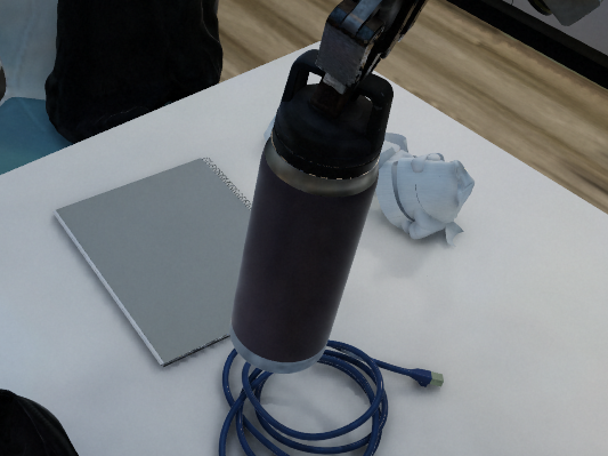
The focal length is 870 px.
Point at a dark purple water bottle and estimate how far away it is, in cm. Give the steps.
Position in the image: (289, 248)
Edges: (244, 244), (350, 271)
Apparent span = √((350 − 244)² + (271 − 244)²) = 109 px
Actual span ≈ 8.3 cm
Depth = focal length × actual span ÷ apparent span = 870 × 8.3 ÷ 109 = 66.2 cm
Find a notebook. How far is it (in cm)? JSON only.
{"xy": [139, 253], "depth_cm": 98.5}
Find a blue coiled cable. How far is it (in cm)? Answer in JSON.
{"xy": [424, 377], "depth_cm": 86.8}
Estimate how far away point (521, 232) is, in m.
1.060
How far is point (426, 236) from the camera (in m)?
1.030
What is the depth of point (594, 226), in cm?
107.5
